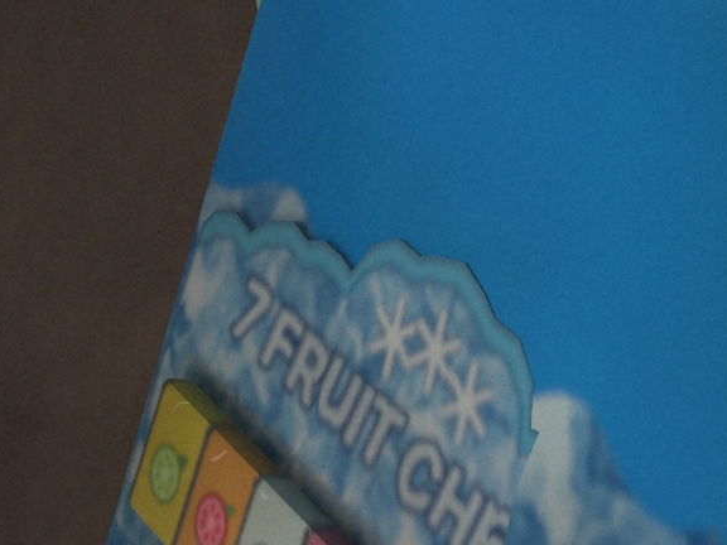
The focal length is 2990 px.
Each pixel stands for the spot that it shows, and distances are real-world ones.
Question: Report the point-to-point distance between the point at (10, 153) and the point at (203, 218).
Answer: 2084 millimetres

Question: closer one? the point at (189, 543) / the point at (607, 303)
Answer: the point at (607, 303)

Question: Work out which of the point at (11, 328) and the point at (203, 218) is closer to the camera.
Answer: the point at (203, 218)

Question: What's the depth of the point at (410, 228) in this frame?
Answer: 464 millimetres

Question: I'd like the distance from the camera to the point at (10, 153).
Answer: 2581 millimetres

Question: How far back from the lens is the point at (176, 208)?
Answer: 2340 millimetres

